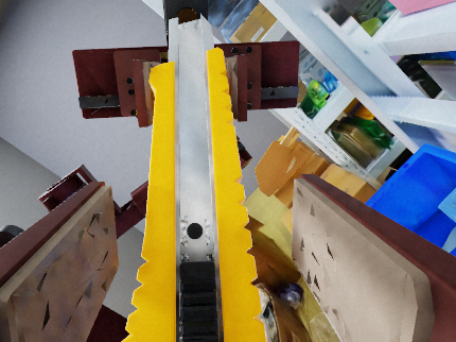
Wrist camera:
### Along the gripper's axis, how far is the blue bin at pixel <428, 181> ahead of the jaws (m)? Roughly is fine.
0.25 metres or so.

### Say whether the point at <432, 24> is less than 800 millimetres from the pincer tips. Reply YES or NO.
YES.

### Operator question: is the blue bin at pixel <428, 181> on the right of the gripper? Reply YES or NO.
YES.

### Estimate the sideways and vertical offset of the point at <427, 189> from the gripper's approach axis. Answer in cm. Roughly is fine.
Go 29 centimetres right and 8 centimetres down.

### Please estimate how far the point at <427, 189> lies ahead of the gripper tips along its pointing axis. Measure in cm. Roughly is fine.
Looks like 25 centimetres.

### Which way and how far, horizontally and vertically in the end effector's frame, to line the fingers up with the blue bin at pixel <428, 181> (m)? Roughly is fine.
Move 0.29 metres right and 0.07 metres down.

